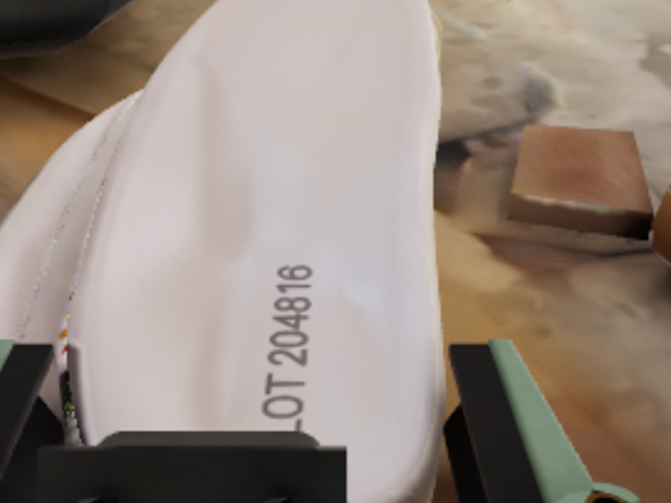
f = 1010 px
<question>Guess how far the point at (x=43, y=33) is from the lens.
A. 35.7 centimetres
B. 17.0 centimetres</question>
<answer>A</answer>
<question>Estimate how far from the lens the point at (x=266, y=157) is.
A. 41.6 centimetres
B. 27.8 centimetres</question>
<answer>B</answer>
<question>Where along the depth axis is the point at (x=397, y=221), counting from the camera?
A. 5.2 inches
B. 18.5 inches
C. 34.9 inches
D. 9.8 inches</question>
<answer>D</answer>
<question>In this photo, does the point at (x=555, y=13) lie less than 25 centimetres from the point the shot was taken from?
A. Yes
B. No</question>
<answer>B</answer>
